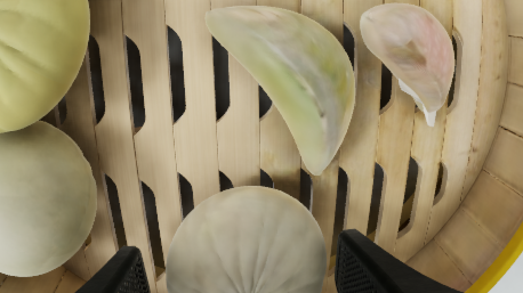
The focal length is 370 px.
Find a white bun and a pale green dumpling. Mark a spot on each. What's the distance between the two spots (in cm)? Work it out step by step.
White bun: pixel (234, 269), depth ≈ 9.4 cm
Pale green dumpling: pixel (312, 115), depth ≈ 9.4 cm
Gap across the image ≈ 4.5 cm
Depth gap = 9.4 - 9.4 = 0.0 cm
Straight-line distance = √(gap across the image² + depth gap²) = √(4.5² + 0.0²) = 4.5 cm
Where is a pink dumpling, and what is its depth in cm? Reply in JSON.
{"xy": [388, 24], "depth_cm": 8.9}
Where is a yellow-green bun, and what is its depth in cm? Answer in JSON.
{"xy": [6, 27], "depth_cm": 7.1}
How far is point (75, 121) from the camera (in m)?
0.118
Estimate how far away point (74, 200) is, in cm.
9.9
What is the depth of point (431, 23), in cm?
9.0
